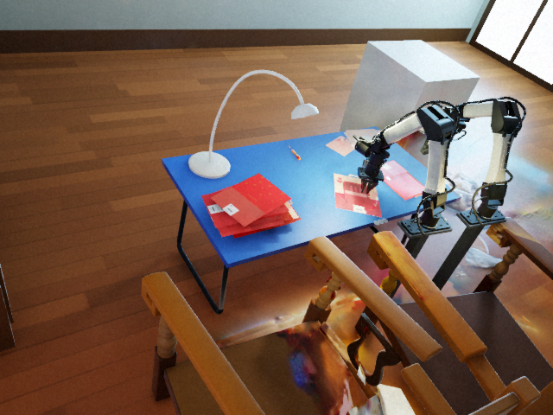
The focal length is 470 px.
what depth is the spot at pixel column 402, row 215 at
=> Approximately 1.96 metres.
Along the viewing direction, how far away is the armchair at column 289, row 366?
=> Roughly 1.58 metres.
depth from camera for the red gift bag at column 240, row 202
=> About 1.68 metres from the camera.
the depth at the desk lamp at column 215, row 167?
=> Roughly 1.89 metres from the viewpoint.
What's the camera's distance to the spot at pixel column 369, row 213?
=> Close to 1.91 metres.
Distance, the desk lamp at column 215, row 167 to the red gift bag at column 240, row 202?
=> Straight line: 0.28 metres.
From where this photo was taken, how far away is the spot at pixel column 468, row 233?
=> Maybe 1.95 metres.
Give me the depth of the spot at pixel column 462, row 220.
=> Roughly 1.87 metres.
